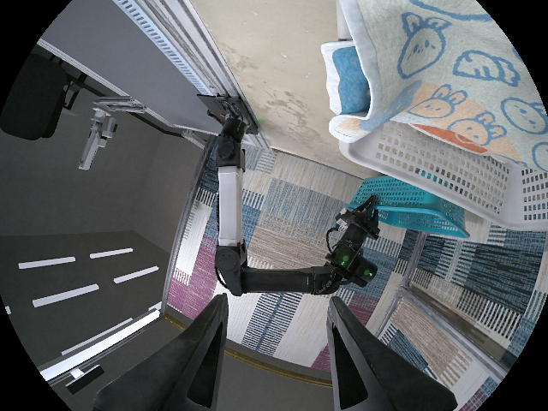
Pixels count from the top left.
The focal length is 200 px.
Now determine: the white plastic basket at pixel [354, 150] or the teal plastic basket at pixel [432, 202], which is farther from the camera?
the teal plastic basket
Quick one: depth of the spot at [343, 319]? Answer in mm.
~71 mm
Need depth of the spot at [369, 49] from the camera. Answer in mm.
~65 mm
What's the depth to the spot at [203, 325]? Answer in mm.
~65 mm
